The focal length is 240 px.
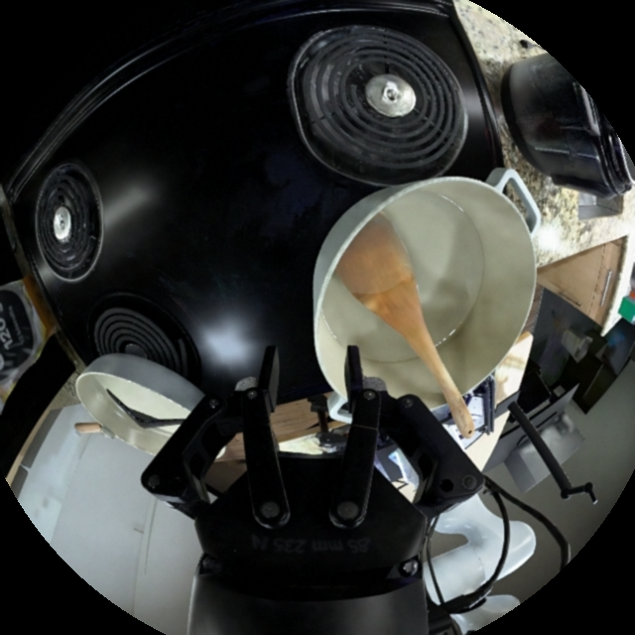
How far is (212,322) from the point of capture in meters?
0.294

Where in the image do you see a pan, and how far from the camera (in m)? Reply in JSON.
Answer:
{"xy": [168, 402], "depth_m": 0.347}

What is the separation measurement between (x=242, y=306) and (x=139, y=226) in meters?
0.166

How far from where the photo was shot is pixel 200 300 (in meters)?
0.277

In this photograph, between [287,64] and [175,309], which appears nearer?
[287,64]

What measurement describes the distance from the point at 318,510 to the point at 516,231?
26.8cm

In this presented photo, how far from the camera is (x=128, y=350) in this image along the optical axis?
296 millimetres

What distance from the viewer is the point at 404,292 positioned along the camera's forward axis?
25.8cm

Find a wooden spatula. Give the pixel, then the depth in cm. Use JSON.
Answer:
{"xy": [399, 303], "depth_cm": 25.9}

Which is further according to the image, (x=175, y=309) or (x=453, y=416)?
(x=175, y=309)

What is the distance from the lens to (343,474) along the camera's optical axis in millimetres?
72

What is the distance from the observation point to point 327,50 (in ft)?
0.458

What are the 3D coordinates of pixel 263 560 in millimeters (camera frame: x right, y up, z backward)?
(-17, -76, -47)

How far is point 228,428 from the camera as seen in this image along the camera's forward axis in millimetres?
107

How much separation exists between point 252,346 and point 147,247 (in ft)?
0.625

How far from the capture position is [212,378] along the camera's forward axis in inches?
13.41

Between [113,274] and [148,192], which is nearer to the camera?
[148,192]

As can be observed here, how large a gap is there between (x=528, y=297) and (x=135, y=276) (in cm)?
47.3

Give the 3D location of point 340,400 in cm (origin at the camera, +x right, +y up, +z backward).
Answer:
(2.3, -8.2, -23.0)
